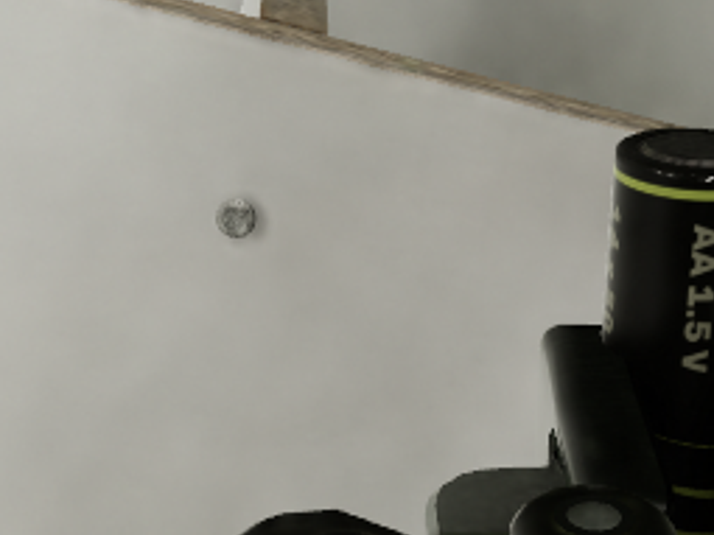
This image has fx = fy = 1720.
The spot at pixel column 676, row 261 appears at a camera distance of one hundred fifty millimetres.
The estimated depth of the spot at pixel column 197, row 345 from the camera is three hundred sixteen millimetres.
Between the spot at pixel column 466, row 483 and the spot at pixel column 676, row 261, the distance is twenty-eight millimetres.
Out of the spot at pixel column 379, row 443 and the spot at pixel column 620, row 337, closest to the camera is the spot at pixel column 620, row 337.
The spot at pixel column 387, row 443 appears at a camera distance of three hundred twenty-four millimetres.
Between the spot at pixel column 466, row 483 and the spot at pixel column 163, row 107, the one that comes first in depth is the spot at pixel column 466, row 483.
